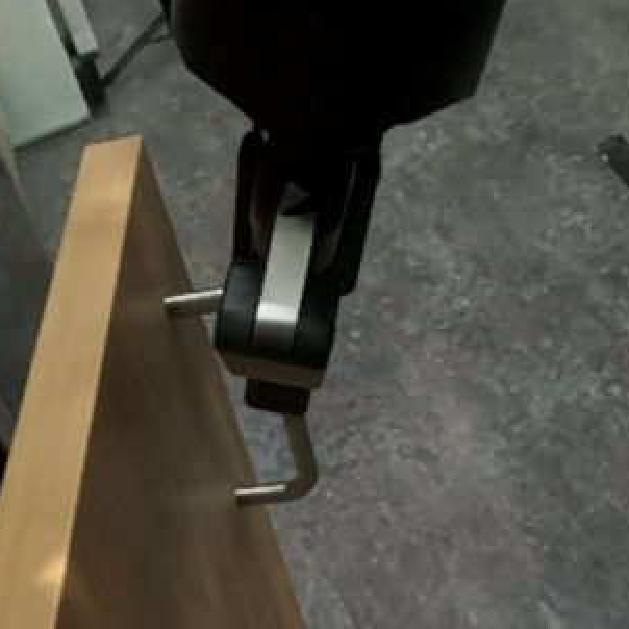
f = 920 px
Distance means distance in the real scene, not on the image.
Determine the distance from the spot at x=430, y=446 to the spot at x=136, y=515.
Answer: 836 mm
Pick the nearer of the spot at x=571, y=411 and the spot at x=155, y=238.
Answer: the spot at x=155, y=238
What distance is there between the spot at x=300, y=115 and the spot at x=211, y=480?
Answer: 155 mm
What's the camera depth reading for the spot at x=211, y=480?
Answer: 315 mm
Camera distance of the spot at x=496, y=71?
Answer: 1578 mm
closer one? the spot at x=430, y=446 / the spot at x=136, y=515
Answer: the spot at x=136, y=515
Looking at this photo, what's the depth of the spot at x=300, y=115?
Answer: 199 mm
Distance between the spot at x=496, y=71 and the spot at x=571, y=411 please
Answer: 725 mm
